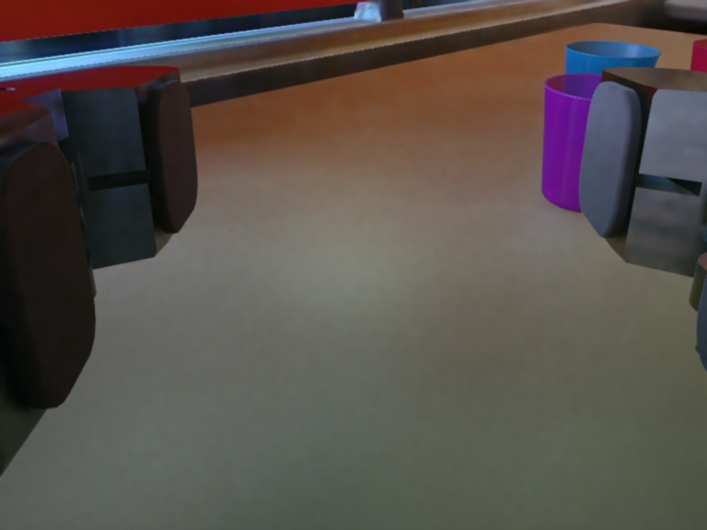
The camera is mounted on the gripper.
<question>Pixel (23, 101) vs pixel (494, 138), which is nearer the lens?</question>
<answer>pixel (23, 101)</answer>
<question>Pixel (210, 77) vs pixel (699, 288), which is nearer the lens?</question>
<answer>pixel (699, 288)</answer>
<question>Pixel (647, 109) vs pixel (613, 0), which is nearer the lens?</question>
<answer>pixel (647, 109)</answer>
<question>What's the camera depth reading for pixel (110, 211)?</question>
<answer>4.5 inches</answer>
